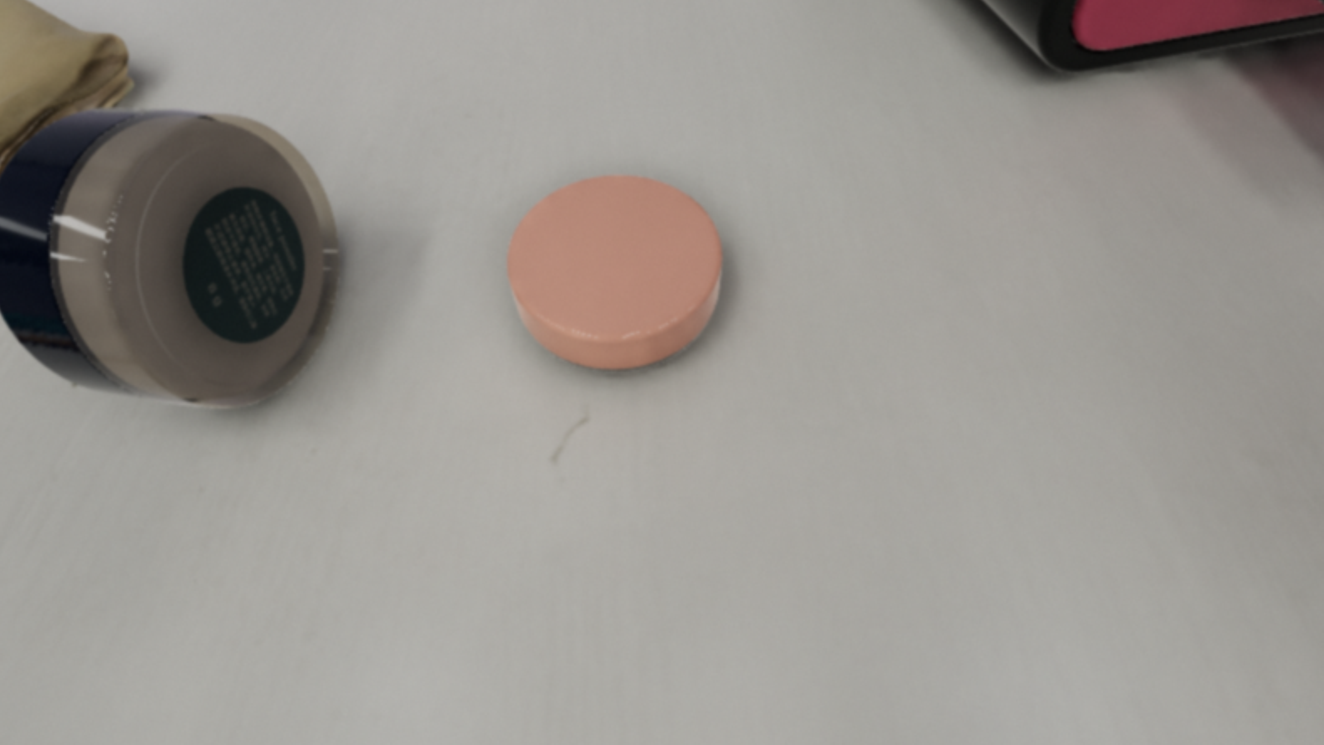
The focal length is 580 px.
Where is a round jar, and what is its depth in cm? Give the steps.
Position in the image: (208, 317)
Edge pixels: (179, 404), (210, 112)
Size in pixels = √((210 − 179)² + (404 − 112)²) = 294 px
True size ≈ 5.9 cm
Depth = focal length × true size / size in pixels = 580 × 5.9 / 294 = 11.6 cm
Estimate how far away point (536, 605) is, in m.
0.122
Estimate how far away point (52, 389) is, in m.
0.154
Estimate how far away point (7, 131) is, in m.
0.188
